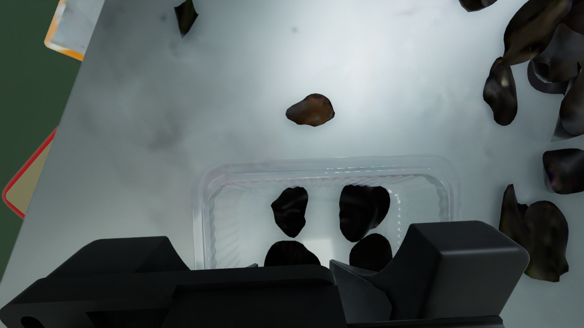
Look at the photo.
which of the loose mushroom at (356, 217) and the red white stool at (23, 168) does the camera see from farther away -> red white stool
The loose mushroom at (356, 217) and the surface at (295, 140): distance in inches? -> 3
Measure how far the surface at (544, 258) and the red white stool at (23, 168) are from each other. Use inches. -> 36
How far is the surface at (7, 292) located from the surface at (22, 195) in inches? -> 20
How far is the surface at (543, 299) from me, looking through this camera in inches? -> 7
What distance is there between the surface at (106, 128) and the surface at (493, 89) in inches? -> 13
